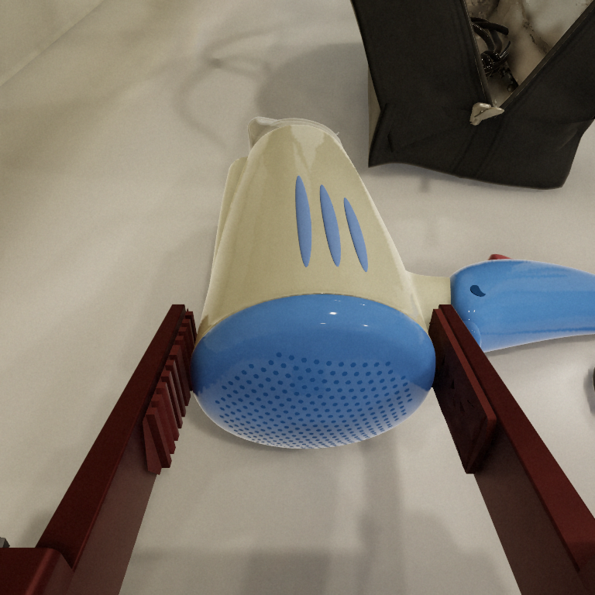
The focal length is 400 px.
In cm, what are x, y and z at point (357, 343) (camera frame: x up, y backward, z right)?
(-1.1, -9.6, 1.4)

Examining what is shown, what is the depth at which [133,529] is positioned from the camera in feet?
0.283

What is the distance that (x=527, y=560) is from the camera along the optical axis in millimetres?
77

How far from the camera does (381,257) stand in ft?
0.380

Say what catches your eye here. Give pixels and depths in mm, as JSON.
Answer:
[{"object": "black coiled cord", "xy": [496, 60], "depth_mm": 299}]

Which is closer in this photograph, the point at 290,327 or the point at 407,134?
the point at 290,327

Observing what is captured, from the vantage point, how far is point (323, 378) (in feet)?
0.328

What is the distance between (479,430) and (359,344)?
0.111 feet

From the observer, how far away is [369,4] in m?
0.185

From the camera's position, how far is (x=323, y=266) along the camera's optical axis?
0.103 metres

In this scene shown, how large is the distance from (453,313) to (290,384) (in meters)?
0.055

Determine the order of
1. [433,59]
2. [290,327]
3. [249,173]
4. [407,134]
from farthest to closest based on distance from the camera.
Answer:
[407,134], [433,59], [249,173], [290,327]

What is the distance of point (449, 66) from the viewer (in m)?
0.195

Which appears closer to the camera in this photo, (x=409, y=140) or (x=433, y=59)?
(x=433, y=59)

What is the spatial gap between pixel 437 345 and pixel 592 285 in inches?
3.53

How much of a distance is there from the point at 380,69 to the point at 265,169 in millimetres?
98

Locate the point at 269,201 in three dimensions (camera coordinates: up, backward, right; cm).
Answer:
(3.2, -13.2, -0.9)

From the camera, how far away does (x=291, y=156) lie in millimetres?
157
